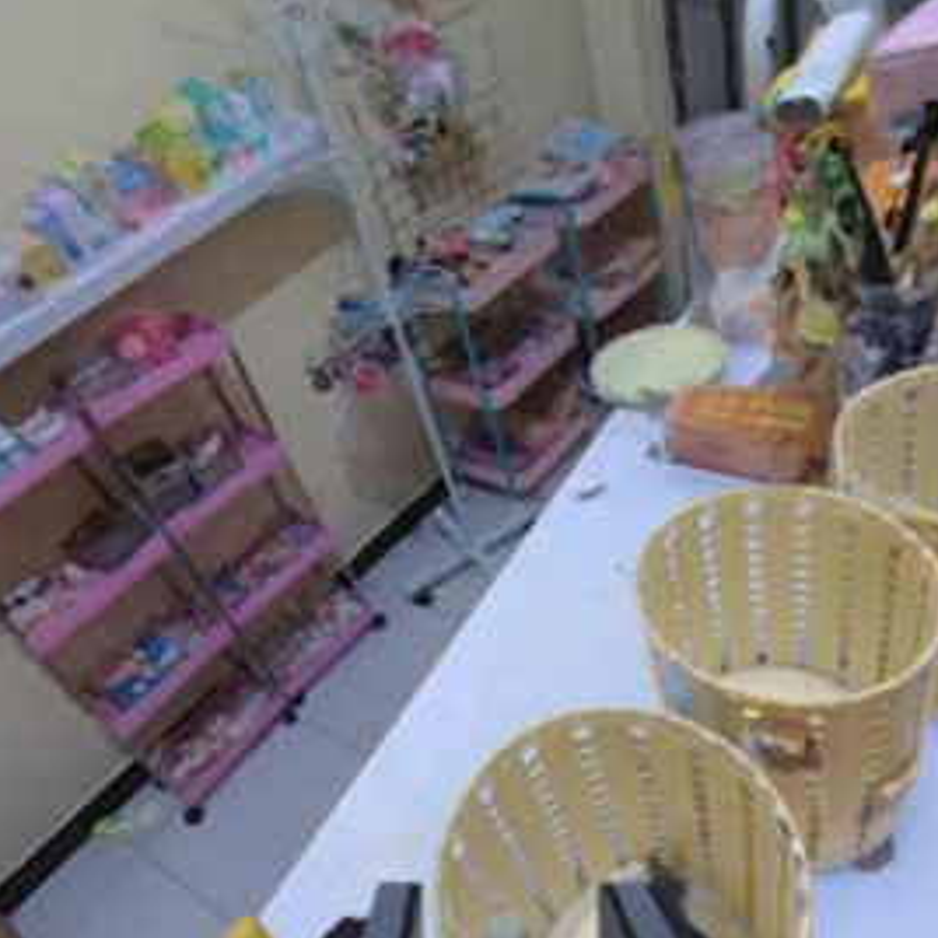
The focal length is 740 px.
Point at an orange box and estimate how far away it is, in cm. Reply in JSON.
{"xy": [768, 449], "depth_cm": 36.9}
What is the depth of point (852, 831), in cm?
22.8
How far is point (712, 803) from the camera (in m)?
0.20
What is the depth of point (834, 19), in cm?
52.2
